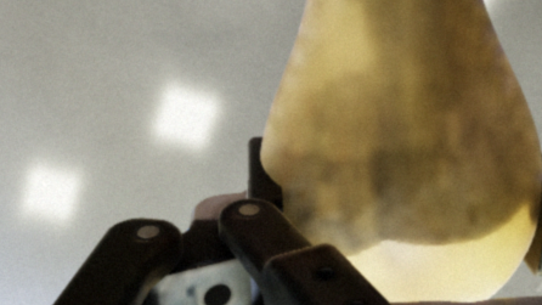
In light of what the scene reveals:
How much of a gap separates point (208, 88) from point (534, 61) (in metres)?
0.13

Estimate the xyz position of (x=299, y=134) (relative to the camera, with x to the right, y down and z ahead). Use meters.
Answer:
(0.006, -0.004, 0.129)

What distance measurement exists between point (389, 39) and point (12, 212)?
0.862ft

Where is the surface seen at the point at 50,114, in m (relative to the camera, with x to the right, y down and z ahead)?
(-0.096, -0.016, 0.285)

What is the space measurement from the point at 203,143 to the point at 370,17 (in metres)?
0.19

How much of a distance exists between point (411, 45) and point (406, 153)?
20 millimetres

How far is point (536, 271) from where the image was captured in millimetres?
141

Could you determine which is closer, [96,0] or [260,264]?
[260,264]

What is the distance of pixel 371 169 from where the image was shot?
0.12 m

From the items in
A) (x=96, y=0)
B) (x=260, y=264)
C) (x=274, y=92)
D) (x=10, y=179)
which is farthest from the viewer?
(x=10, y=179)

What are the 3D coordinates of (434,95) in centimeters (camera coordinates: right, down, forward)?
(2.9, -1.0, 11.5)

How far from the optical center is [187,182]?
1.018 feet

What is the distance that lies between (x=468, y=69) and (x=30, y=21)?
19.3 centimetres

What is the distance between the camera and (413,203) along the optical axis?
0.397 ft

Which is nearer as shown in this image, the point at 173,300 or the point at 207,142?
the point at 173,300

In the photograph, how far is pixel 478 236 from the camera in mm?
125

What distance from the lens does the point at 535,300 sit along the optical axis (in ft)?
0.34

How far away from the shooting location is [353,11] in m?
0.11

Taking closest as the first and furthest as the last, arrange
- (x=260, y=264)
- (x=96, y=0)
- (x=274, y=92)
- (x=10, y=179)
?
1. (x=260, y=264)
2. (x=96, y=0)
3. (x=274, y=92)
4. (x=10, y=179)

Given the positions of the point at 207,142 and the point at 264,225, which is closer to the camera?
the point at 264,225

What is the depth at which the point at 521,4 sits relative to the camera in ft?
0.81

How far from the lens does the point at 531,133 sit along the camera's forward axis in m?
0.13

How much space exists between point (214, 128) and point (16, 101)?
8.5 cm
